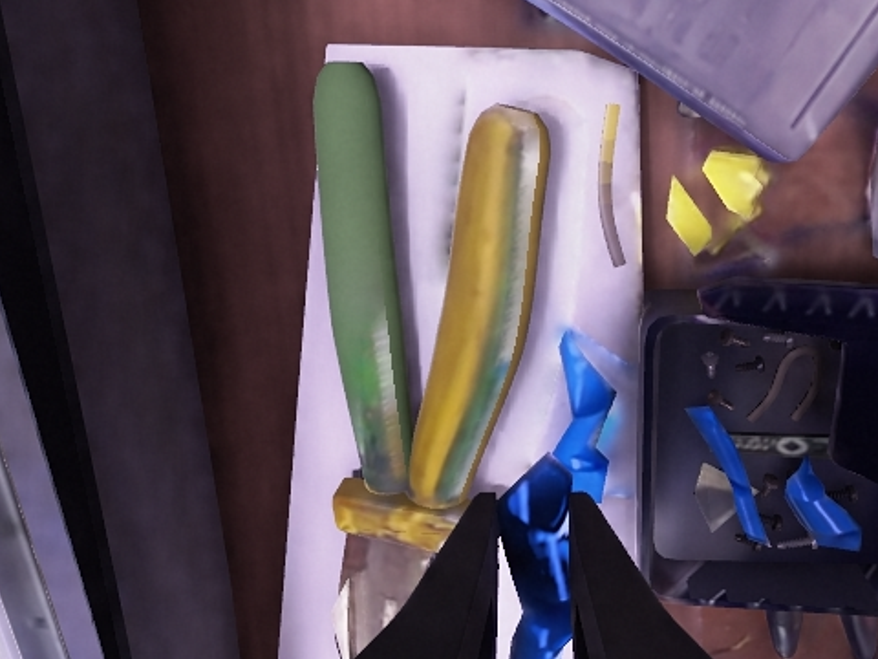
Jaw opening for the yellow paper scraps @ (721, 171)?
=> approximately 16 millimeters
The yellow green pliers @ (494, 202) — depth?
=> approximately 155 millimeters
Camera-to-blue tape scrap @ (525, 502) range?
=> approximately 100 millimeters
